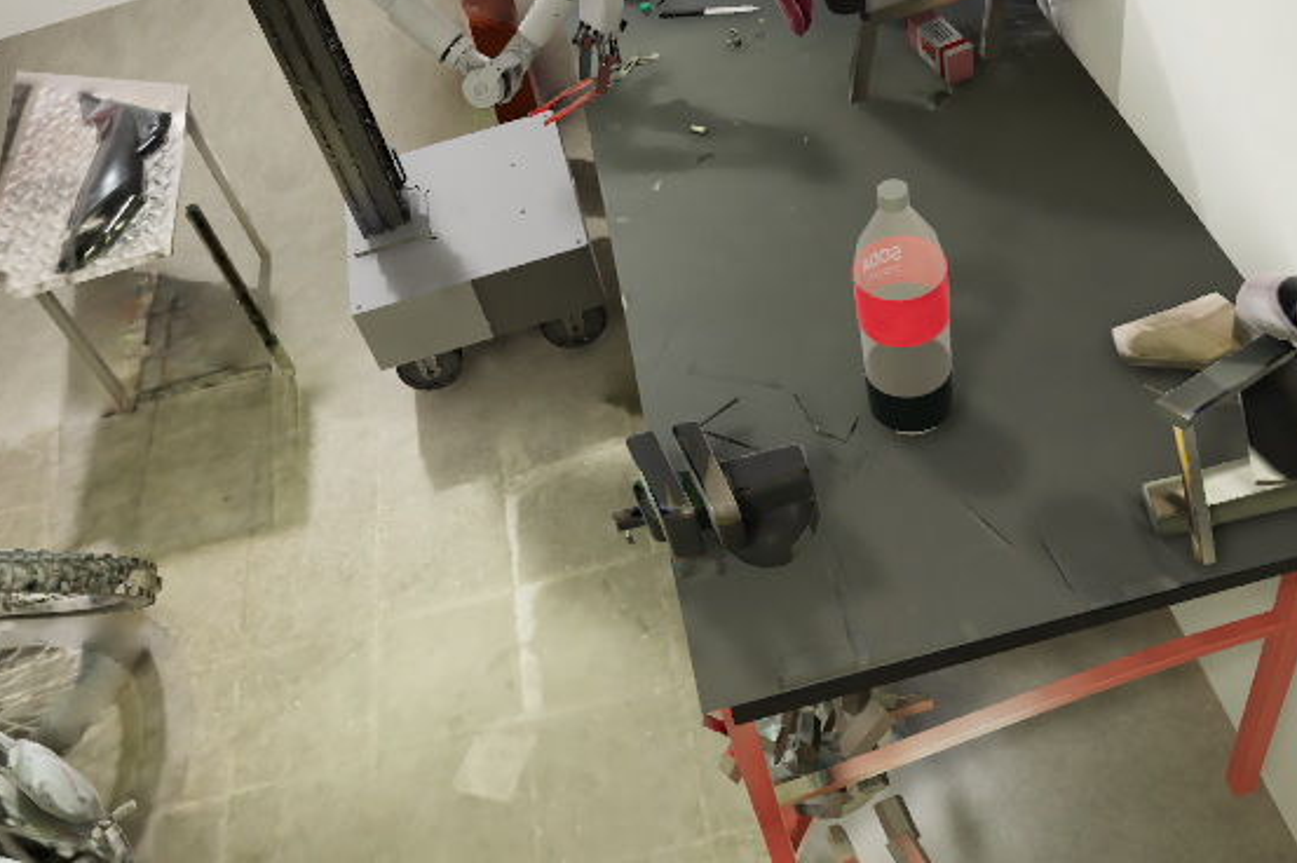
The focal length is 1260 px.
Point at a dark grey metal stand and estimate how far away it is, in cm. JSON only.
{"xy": [894, 10], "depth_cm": 203.6}
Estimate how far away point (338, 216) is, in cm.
379.3
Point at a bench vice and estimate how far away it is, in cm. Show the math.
Pixel: (772, 486)
Edges: (639, 480), (820, 515)
Size in the image = √((820 − 639)² + (515 − 480)²) = 184 px
Real size ≈ 23.5 cm
Distance = focal length × real size ÷ size in the image = 1260 × 23.5 ÷ 184 = 160.9 cm
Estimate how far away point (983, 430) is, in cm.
161.3
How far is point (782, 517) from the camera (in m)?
1.537
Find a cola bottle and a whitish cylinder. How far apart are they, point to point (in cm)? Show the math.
Cola bottle: at (892, 352), depth ≈ 151.5 cm
Whitish cylinder: at (1265, 308), depth ≈ 148.4 cm
Offset in the image plane ≈ 43.6 cm
Depth offset = 151.5 − 148.4 = 3.1 cm
Total distance = √(offset in the image plane² + depth offset²) = √(43.6² + 3.1²) = 43.7 cm
